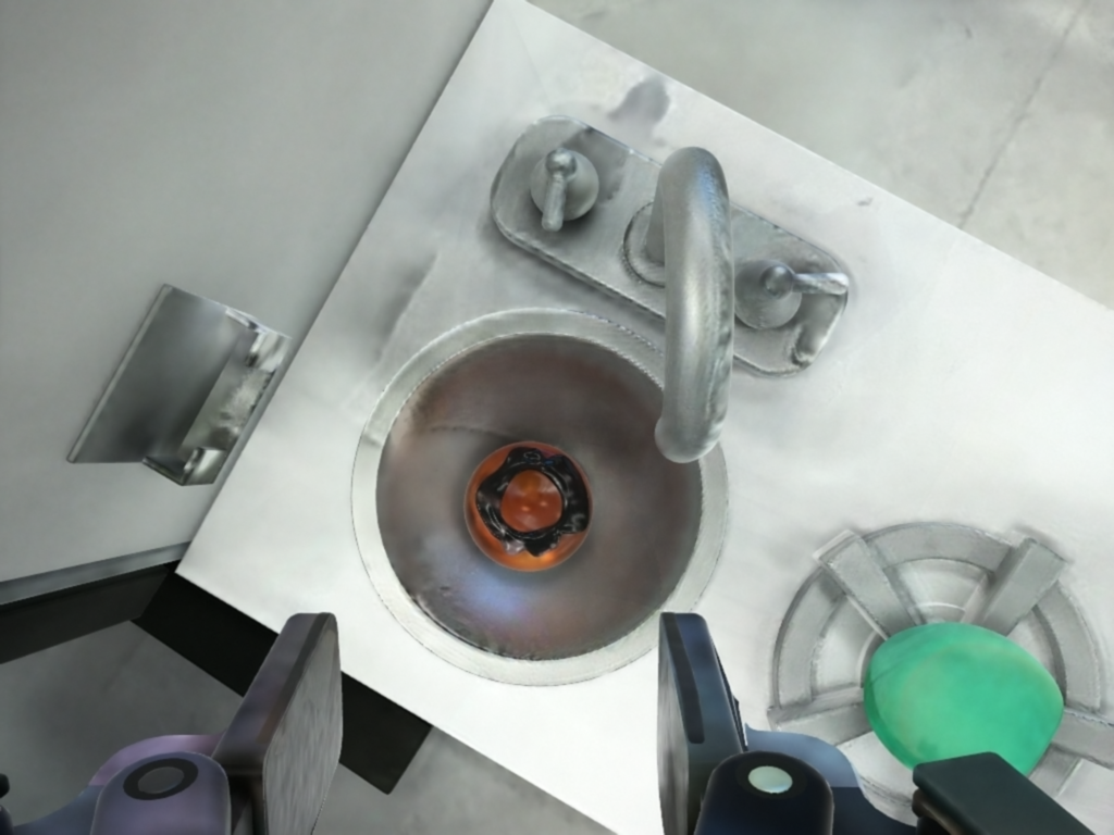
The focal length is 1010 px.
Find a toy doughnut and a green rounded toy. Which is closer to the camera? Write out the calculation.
Toy doughnut: pixel (515, 498), depth ≈ 46.8 cm
Green rounded toy: pixel (925, 674), depth ≈ 36.6 cm
Compare the depths: 36.6 < 46.8
Answer: green rounded toy
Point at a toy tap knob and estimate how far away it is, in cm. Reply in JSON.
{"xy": [775, 303], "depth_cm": 39.2}
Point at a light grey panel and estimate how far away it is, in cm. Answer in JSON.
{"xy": [118, 566], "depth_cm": 39.4}
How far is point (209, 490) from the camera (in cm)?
44.9
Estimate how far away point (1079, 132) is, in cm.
86.9
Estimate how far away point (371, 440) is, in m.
0.445
